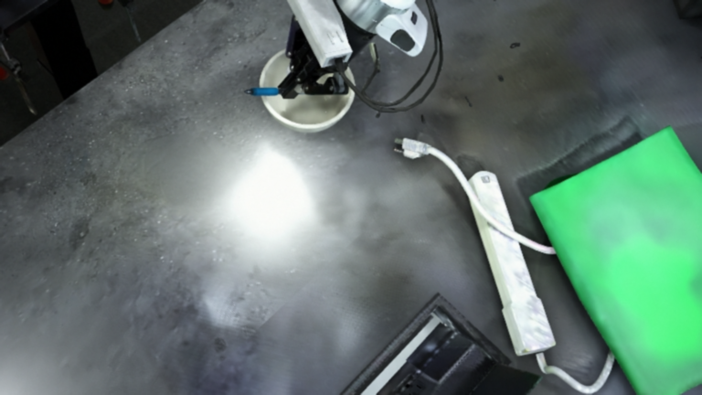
[INFO] the blue pen at column 265, row 90 distance from viewpoint (inches): 42.1
[INFO] the spot at column 146, row 325 camera range (inches): 40.2
[INFO] the white power strip at column 490, row 210 z-depth (inches): 42.9
[INFO] range the blue pen at column 265, row 90 to the white power strip at column 490, row 210 (inches): 13.6
